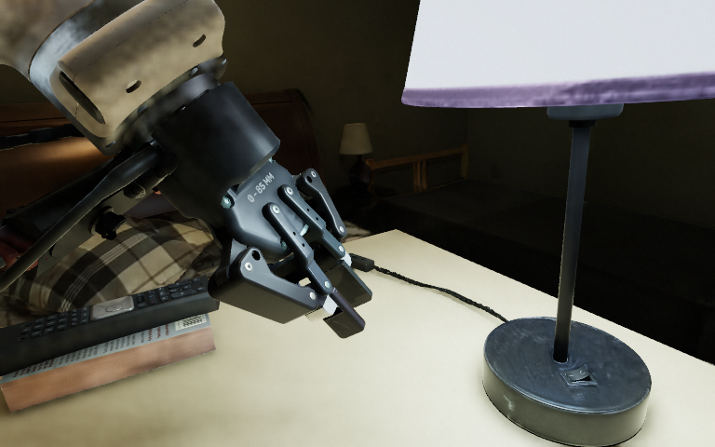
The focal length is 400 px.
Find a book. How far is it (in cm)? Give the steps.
Position in the image: (60, 385)
Endpoints: (102, 343), (113, 381)
Size in pixels = sqrt((113 - 102)**2 + (381 - 343)**2) = 40 px
Actual size ~ 3.7 cm
Depth = focal length * actual size / size in pixels = 400 * 3.7 / 40 = 37.0 cm
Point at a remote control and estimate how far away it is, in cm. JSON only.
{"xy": [83, 333], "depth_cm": 36.8}
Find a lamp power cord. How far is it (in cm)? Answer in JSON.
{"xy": [491, 312], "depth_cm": 43.1}
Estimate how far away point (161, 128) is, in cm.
20.2
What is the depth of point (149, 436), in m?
0.311
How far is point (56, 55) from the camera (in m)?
0.184
